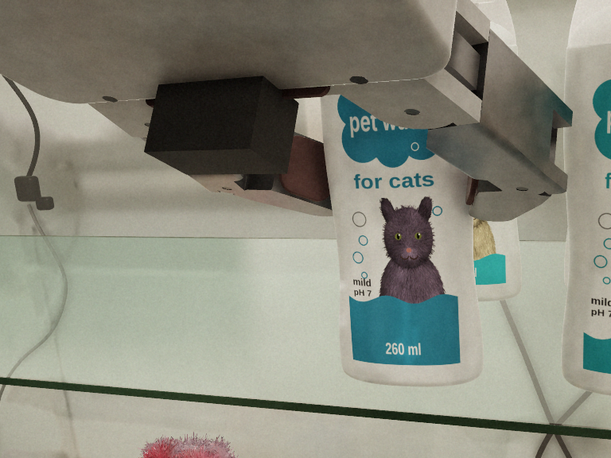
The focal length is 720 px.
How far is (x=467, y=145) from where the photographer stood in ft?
0.812

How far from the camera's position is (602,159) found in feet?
1.040

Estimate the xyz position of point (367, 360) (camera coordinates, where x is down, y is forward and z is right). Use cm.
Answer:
(6.7, 36.6, 3.1)

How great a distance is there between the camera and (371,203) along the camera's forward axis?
1.130ft

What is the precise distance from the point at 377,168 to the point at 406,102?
0.118 meters

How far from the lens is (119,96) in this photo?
0.249 meters

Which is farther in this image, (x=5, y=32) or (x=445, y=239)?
(x=445, y=239)

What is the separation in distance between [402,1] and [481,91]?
7.6 cm

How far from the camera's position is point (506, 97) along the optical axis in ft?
0.795

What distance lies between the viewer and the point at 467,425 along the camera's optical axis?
1.109ft

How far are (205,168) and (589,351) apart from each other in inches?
8.43

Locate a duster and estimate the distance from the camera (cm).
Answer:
(212,450), 80.5 cm

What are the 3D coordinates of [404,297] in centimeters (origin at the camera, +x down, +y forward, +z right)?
(3.4, 35.1, 4.8)

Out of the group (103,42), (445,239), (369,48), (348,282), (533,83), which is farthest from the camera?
(348,282)

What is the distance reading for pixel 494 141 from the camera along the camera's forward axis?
24.1 centimetres

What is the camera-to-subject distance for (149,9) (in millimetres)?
185

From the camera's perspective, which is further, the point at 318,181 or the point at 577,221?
the point at 318,181

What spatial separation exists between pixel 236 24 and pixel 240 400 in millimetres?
239
